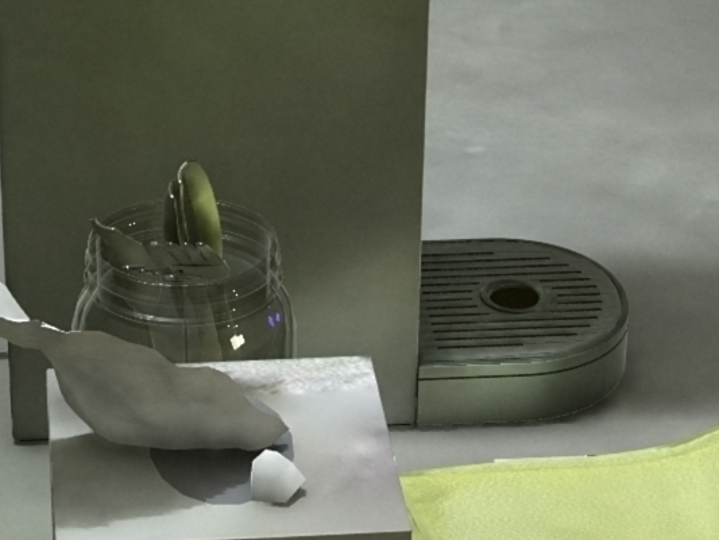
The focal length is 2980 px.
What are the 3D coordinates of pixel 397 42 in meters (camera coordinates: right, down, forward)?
(0.014, -0.087, 1.148)

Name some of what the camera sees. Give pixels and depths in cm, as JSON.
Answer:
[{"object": "tissue", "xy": [139, 402], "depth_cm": 94.5}]

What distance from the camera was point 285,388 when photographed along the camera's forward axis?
39.82 inches

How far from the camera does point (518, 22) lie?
62.88 inches

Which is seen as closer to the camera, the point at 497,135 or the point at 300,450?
the point at 300,450

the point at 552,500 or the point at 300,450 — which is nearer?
the point at 300,450

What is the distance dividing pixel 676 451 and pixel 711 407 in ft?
0.266

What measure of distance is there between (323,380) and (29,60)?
0.660 ft

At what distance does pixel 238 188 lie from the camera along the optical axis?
1.171m

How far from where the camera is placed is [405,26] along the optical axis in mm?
1145

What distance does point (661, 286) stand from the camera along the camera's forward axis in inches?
52.93

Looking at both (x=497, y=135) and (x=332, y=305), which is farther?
(x=497, y=135)

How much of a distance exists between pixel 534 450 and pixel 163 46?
23.2cm

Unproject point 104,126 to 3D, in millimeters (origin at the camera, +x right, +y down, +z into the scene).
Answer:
(-99, -56, 1151)

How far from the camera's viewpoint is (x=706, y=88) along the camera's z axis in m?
1.529

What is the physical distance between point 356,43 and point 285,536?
274 mm

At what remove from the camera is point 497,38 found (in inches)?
62.14

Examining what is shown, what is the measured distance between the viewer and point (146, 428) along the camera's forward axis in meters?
0.969
